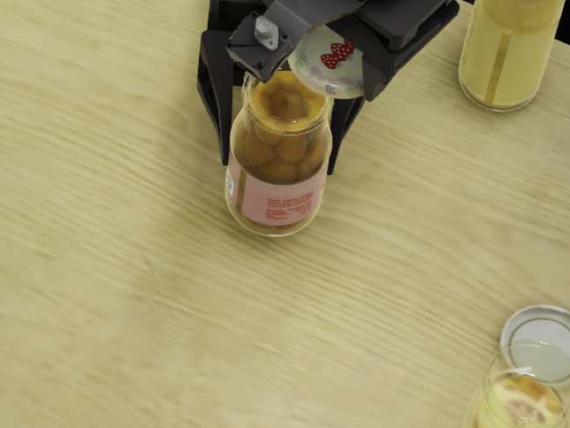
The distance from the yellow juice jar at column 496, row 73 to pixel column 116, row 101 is 0.25m.
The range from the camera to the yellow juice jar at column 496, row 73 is 1.56m.
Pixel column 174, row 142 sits 1.56m from the camera.
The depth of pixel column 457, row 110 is 1.59m.
